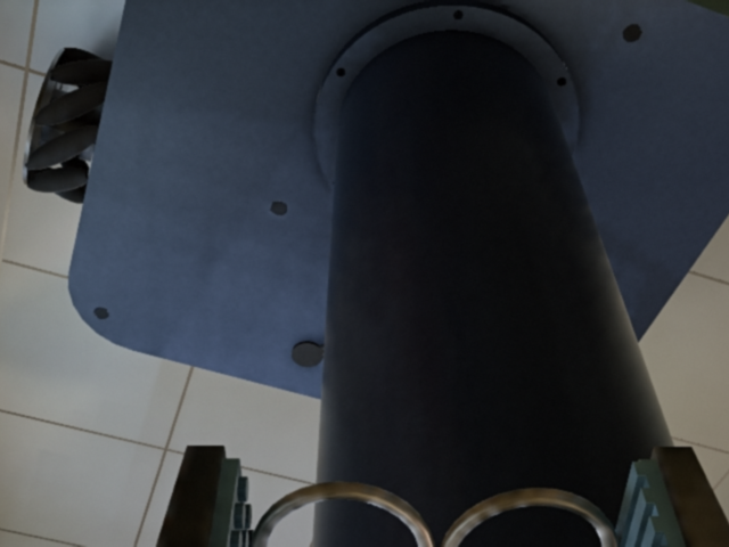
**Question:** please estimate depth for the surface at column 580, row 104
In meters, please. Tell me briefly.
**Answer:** I'd estimate 0.670 m.

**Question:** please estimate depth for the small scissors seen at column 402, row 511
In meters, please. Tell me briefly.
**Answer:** I'd estimate 0.118 m.

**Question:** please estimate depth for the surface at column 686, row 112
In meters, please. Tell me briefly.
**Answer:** I'd estimate 0.673 m.

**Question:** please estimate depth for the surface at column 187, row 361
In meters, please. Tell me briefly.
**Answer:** I'd estimate 0.820 m.

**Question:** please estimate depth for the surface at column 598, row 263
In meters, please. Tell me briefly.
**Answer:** I'd estimate 0.449 m.

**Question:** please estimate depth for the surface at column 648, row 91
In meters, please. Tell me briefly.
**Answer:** I'd estimate 0.664 m.

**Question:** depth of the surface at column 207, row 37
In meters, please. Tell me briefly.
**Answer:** The camera is 0.641 m from the surface at column 207, row 37.

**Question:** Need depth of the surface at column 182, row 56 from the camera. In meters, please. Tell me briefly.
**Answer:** Around 0.649 m.

